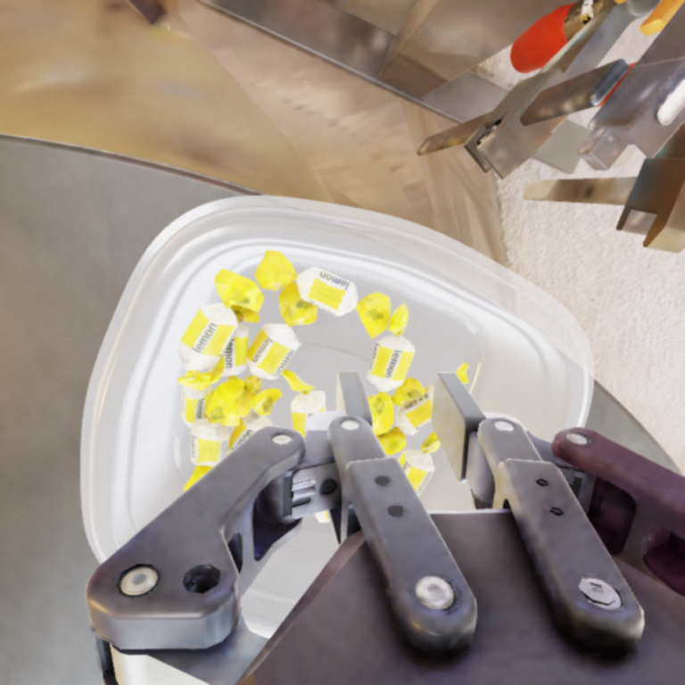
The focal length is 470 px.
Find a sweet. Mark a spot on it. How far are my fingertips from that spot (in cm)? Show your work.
Where the fingertips would meet: pixel (395, 395), depth ≈ 17.2 cm
Sweet: pixel (383, 370), depth ≈ 20.0 cm
Forward = object depth - fingertip depth = 20.0 - 17.2 = 2.8 cm
Right of the fingertips ≈ -0.2 cm
Down from the fingertips ≈ -0.7 cm
Straight-line distance = √(forward² + right² + down²) = √(2.8² + (-0.2)² + (-0.7)²) = 2.9 cm
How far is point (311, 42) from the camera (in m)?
0.744
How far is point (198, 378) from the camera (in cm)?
18.7
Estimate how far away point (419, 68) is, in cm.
61.1
